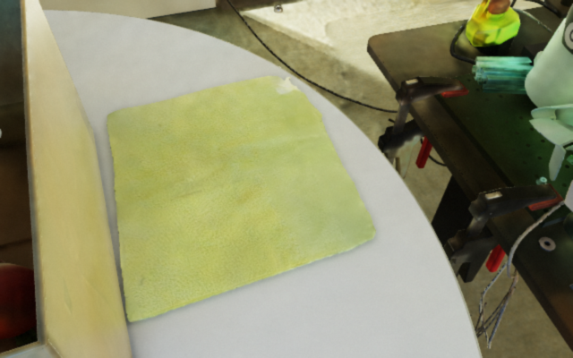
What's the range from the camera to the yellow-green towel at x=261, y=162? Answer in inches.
That's 27.4 inches.
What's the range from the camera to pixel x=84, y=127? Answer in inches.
That's 25.8 inches.
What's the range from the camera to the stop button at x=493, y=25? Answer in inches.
That's 31.3 inches.
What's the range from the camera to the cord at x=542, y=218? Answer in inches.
That's 23.2 inches.
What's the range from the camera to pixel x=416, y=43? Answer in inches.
That's 33.9 inches.
